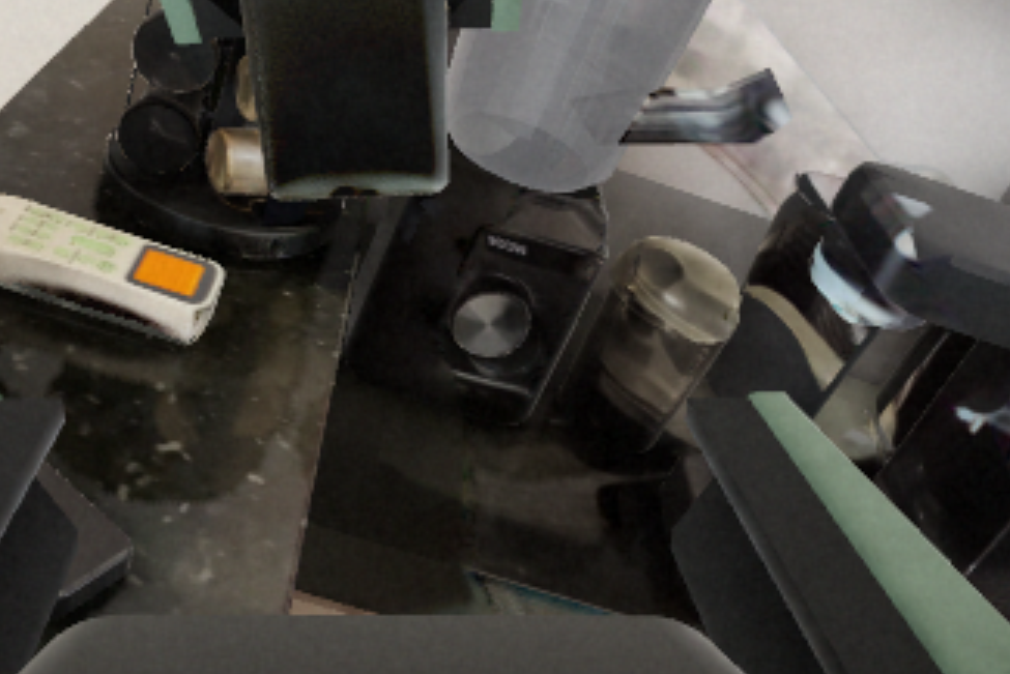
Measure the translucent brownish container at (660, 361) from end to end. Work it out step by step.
Actual span: about 17.8 cm
Edge pixels: (601, 443), (698, 248)
Span in the image = sqrt((698 - 601)^2 + (443 - 248)^2) = 218 px
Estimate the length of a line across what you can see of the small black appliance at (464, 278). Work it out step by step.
Actual span: about 17.9 cm
Edge pixels: (370, 247), (579, 316)
Span in the image = sqrt((579 - 370)^2 + (316 - 247)^2) = 220 px
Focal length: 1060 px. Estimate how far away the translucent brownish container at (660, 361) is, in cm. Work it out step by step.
Depth = focal length * actual span / span in the image = 1060 * 17.8 / 218 = 86.6 cm
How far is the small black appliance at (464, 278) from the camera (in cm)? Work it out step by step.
Depth = focal length * actual span / span in the image = 1060 * 17.9 / 220 = 86.2 cm
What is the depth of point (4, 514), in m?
0.107
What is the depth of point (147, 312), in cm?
55.5
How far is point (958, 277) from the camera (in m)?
0.605
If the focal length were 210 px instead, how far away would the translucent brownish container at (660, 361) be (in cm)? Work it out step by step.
Depth = focal length * actual span / span in the image = 210 * 17.8 / 218 = 17.1 cm
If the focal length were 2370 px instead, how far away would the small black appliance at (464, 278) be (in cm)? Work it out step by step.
Depth = focal length * actual span / span in the image = 2370 * 17.9 / 220 = 192.8 cm
